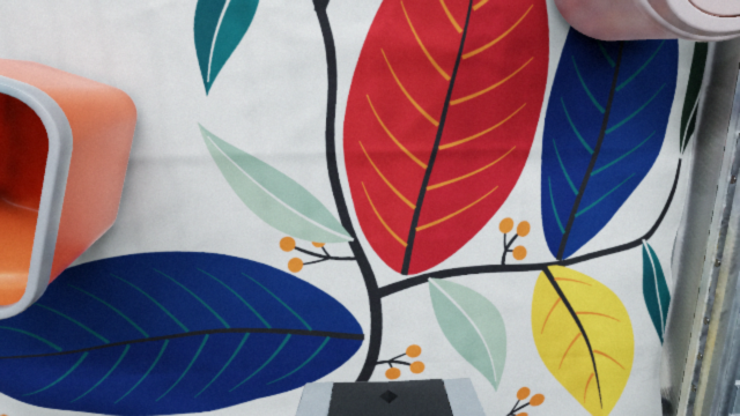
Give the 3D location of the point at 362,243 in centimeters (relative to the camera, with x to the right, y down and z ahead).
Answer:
(-0.7, 3.5, 48.6)

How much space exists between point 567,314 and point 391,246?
0.207 meters

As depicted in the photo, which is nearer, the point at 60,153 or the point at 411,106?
the point at 60,153

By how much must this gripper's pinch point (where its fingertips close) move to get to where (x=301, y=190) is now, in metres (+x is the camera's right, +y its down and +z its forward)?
(-0.069, -0.055, 0.376)

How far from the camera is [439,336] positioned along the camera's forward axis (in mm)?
522

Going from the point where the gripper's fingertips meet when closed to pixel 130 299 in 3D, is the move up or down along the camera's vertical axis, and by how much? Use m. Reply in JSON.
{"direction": "down", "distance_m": 0.053}

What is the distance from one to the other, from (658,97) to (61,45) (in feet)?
1.758

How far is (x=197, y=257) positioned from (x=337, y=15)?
261 millimetres

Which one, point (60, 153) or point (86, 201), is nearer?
point (60, 153)

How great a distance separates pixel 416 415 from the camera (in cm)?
7.4

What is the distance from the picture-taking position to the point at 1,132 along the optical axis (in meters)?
0.428

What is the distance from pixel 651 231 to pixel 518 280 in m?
0.141

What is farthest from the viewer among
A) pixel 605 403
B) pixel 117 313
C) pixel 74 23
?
pixel 605 403

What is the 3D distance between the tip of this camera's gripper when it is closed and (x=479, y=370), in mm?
483

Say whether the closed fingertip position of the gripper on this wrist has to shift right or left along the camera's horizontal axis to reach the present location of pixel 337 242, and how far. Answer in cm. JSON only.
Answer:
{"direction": "left", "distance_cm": 3.6}

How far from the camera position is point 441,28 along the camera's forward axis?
430 millimetres

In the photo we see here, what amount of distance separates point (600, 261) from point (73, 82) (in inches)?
19.93

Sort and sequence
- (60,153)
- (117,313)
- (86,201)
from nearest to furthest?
(60,153) < (86,201) < (117,313)

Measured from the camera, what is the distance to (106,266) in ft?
1.565

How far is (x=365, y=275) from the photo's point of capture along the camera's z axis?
0.497 meters

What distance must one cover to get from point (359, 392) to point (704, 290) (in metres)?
0.503

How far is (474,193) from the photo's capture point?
18.89 inches

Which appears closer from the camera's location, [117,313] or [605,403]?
[117,313]

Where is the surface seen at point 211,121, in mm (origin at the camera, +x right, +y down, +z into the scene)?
(-143, -77, 442)

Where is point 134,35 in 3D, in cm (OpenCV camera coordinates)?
(-19.9, -14.6, 41.7)

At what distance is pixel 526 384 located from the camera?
54.8cm

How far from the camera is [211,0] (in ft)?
1.362
